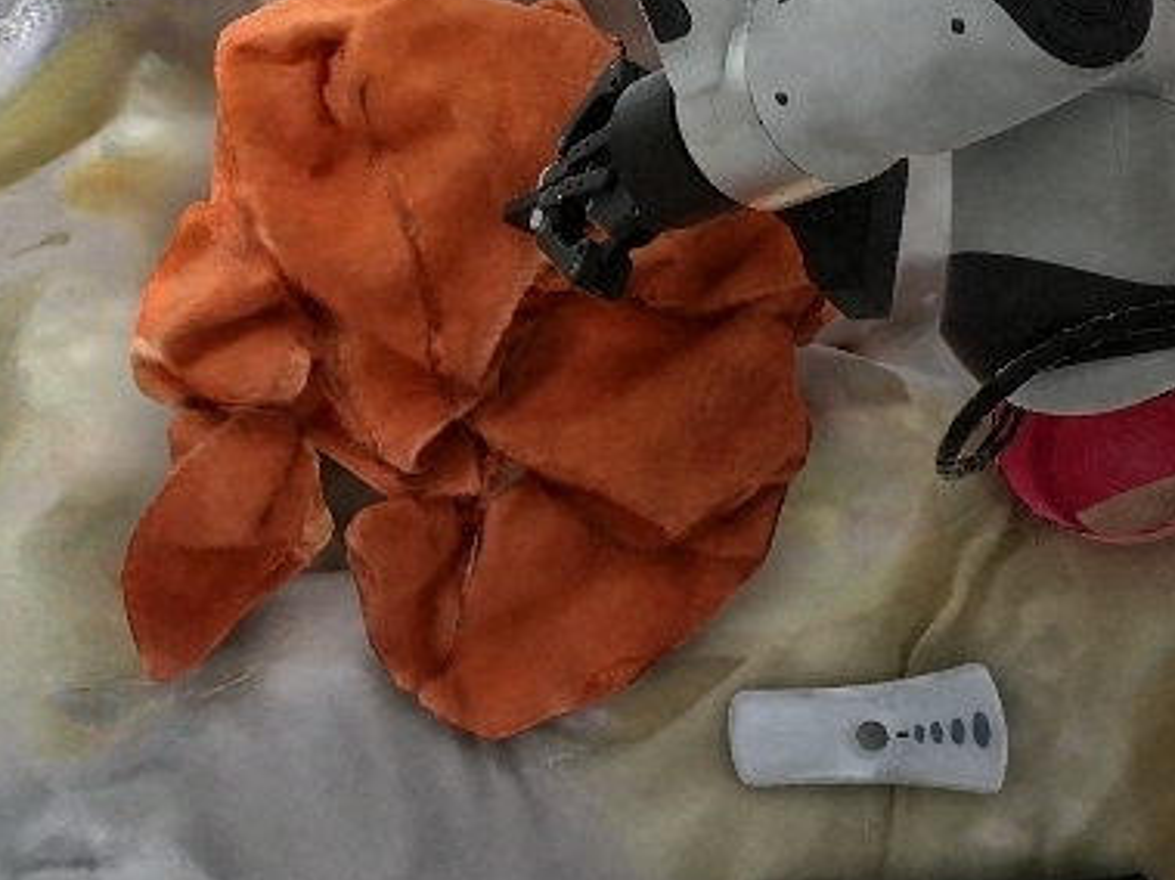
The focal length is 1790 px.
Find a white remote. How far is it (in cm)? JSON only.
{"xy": [888, 732], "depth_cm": 88.9}
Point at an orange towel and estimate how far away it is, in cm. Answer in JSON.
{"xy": [665, 401], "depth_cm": 94.5}
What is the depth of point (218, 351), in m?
0.974
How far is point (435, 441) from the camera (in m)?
0.962
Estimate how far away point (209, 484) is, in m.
0.971
